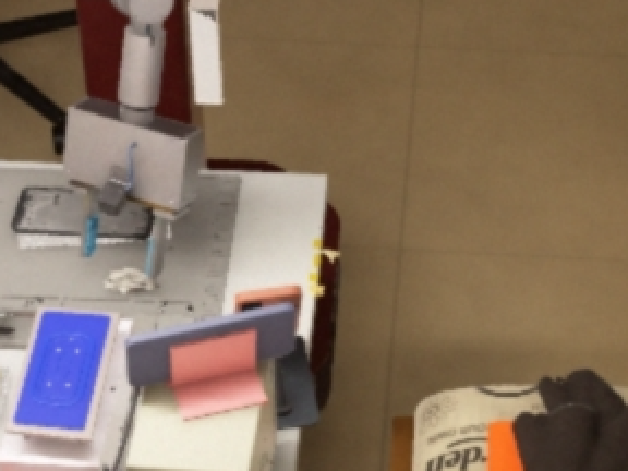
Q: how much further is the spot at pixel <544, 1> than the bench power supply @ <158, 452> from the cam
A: 2.09 metres
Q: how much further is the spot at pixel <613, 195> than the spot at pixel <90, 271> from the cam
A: 1.28 metres
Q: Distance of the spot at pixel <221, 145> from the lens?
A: 3.82 metres
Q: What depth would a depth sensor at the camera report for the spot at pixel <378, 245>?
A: 3.62 metres
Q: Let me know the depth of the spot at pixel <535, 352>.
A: 3.43 metres
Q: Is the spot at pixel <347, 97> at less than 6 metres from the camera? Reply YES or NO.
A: YES
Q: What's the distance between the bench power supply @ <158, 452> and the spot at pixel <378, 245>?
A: 1.62 metres
